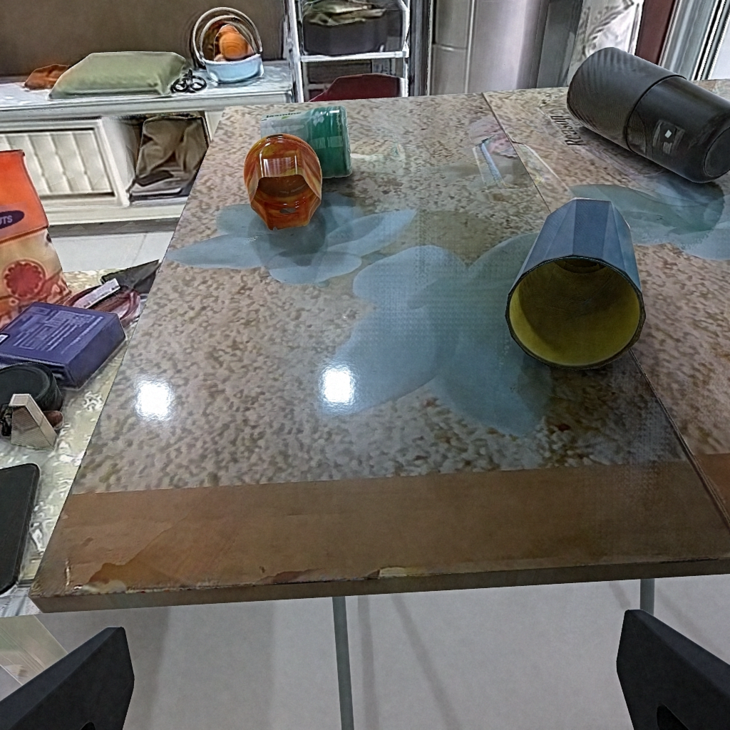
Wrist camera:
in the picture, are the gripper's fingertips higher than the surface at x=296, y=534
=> no
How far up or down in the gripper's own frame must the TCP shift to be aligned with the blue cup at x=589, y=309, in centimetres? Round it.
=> 2 centimetres down
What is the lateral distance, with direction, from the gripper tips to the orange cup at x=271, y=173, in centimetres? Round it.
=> 8 centimetres to the left
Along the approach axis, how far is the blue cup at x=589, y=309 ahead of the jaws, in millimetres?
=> 312 millimetres
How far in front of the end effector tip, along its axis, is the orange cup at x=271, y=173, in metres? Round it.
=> 0.42 metres
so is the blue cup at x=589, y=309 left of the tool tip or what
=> no
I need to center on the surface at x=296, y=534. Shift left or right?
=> left
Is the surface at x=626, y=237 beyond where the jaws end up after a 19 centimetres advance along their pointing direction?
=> yes
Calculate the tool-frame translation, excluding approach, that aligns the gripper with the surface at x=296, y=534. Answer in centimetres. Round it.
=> 4 centimetres to the left, then 9 centimetres down
